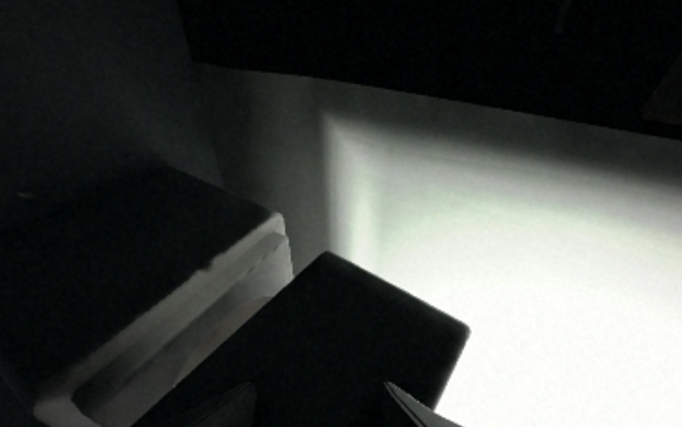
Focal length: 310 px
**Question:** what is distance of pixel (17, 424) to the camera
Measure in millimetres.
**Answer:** About 206 mm from the camera.

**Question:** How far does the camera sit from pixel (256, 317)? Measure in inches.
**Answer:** It's 5.3 in away.

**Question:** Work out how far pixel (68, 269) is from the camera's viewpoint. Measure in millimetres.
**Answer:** 155 mm, roughly.

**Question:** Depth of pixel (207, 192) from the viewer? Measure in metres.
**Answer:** It's roughly 0.212 m from the lens.

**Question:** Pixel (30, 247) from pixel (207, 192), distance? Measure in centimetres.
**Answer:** Around 9.7 cm.

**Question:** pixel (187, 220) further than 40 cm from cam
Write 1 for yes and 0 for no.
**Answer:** 0

